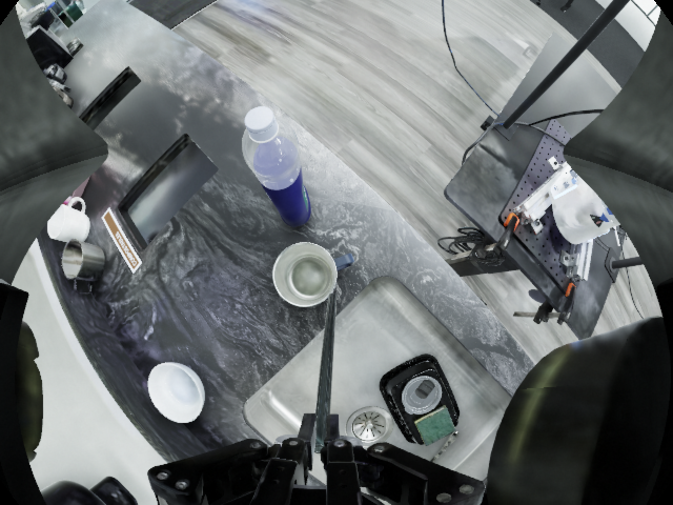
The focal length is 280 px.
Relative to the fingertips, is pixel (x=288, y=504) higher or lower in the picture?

Lower.

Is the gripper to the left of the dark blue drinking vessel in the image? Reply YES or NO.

NO.

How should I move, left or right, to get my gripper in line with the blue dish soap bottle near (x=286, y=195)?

Left.

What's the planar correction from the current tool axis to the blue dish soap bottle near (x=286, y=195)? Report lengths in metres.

0.052 meters left, then 0.204 meters up.

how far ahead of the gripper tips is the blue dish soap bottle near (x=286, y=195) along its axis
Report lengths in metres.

Approx. 0.153 meters.

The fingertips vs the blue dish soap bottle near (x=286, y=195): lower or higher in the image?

Lower.

